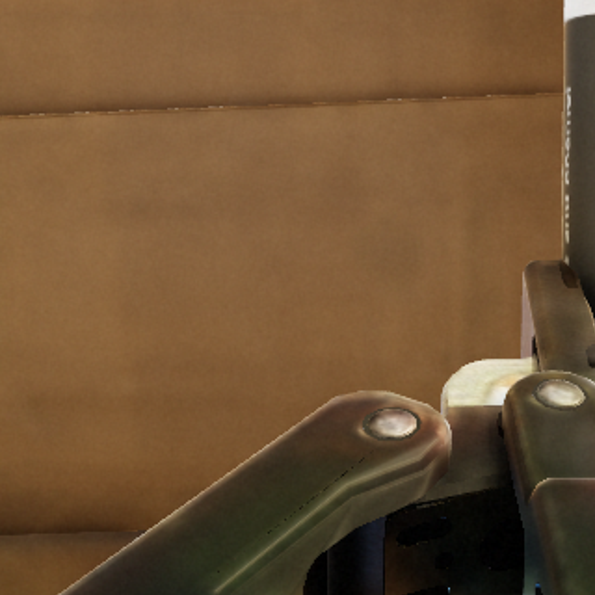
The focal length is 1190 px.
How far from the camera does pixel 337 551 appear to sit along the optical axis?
12.1 centimetres

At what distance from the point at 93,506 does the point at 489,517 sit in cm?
42.3

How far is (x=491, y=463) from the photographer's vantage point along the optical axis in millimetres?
121

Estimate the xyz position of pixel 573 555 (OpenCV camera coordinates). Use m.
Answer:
(0.021, 0.020, 0.093)

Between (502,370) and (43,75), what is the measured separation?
1.177 ft

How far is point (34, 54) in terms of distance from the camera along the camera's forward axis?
1.511 feet

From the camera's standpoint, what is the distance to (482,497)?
11.8 centimetres

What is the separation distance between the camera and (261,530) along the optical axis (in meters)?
0.104

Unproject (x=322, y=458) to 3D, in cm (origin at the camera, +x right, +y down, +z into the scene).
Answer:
(0.2, 1.5, 11.4)

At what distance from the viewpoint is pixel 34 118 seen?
466 mm

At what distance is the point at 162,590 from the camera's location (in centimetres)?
9.7

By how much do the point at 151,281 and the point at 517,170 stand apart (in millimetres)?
152

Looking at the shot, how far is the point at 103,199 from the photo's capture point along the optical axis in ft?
1.556

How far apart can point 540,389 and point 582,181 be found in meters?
0.042

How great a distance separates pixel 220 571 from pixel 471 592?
34 mm

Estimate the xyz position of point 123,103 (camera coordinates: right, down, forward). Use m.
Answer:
(-0.067, -0.075, 0.464)

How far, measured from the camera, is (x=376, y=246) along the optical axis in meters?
0.469
